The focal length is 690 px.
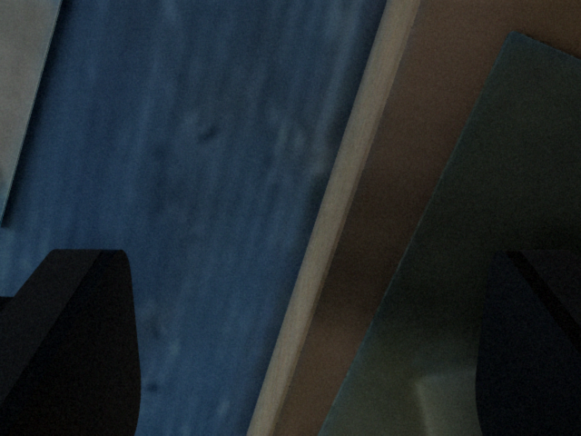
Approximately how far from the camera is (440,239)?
0.096 m

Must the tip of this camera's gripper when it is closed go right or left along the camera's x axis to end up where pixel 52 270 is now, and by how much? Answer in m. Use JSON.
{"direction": "left", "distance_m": 0.024}

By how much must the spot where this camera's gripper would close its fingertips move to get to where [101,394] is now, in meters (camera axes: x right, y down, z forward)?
(-0.019, 0.002, -0.008)

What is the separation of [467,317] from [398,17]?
0.044m

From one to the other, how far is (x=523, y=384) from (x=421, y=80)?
42 millimetres

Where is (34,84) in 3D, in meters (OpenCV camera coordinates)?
(-0.041, -0.022, 0.111)

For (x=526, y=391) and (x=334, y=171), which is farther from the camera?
(x=334, y=171)

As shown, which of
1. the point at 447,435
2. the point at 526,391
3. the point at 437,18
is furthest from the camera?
the point at 447,435

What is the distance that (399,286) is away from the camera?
0.325 feet

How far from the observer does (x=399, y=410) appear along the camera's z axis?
107 millimetres

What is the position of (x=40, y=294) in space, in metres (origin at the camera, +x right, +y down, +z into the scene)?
(-0.022, 0.007, 0.060)

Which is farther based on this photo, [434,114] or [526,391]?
[434,114]

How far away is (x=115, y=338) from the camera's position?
0.068 meters

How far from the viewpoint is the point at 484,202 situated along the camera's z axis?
9.4cm

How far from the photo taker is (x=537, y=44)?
0.283 feet

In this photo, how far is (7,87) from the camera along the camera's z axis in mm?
111

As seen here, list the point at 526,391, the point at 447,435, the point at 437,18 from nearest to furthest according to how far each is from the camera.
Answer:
the point at 526,391, the point at 437,18, the point at 447,435

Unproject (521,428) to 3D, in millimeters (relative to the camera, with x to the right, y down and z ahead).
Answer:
(21, 19, 64)

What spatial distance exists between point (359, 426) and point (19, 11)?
0.084m

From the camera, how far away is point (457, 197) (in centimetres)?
9.4

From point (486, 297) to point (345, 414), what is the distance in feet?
0.136

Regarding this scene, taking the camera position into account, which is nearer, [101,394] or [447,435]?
[101,394]

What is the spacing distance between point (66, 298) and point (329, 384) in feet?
0.186

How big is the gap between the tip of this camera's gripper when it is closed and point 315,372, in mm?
36

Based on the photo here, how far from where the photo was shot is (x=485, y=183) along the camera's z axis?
93 millimetres

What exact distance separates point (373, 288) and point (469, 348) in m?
0.018

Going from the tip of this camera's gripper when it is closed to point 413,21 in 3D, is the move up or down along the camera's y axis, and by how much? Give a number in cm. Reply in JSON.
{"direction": "up", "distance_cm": 3.9}
